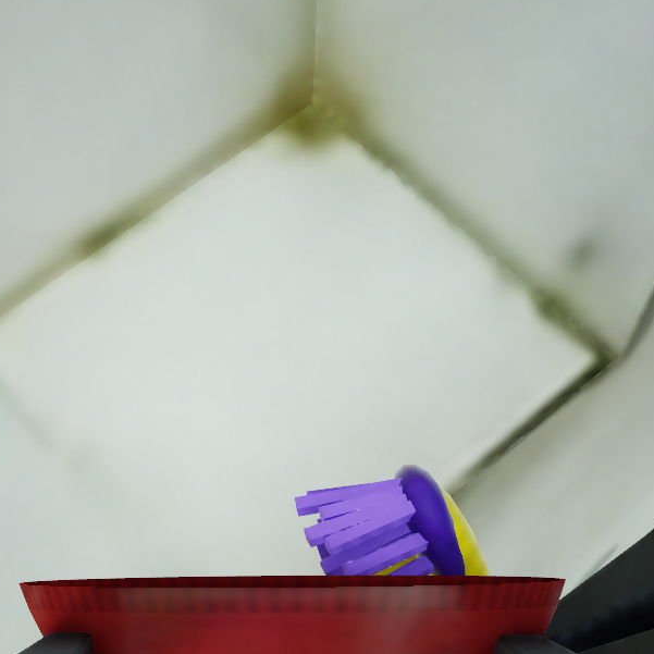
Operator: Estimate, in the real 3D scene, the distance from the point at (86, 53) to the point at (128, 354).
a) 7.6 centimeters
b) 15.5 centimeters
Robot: a
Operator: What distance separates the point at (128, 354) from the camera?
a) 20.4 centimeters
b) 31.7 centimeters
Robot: b
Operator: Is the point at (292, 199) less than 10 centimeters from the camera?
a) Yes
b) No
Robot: b
